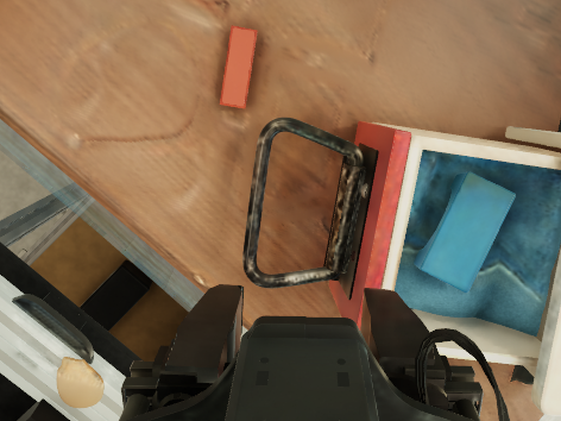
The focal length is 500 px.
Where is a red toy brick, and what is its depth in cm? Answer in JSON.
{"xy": [238, 64], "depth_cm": 30.5}
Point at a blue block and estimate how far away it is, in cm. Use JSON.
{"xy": [487, 212], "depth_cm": 27.1}
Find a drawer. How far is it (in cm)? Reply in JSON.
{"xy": [373, 246], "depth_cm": 25.5}
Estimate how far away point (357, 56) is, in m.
0.323
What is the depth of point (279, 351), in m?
0.108
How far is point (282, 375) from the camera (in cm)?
10.1
